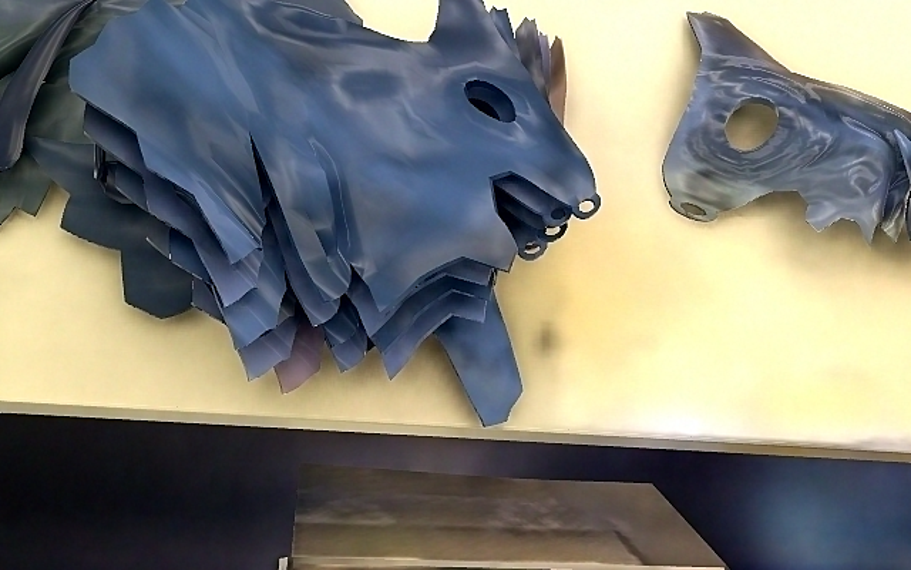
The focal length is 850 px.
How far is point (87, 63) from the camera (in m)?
0.268
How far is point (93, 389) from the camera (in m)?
0.311
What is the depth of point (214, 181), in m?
0.267
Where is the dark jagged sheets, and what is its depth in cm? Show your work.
Location: (338, 175)
Opposite edges: (142, 158), (586, 158)
Size in pixels = 586 − 142 = 444 px
Physical size ≈ 14.9 cm
Distance from the camera = focal length × physical size ÷ size in pixels = 850 × 14.9 ÷ 444 = 28.5 cm
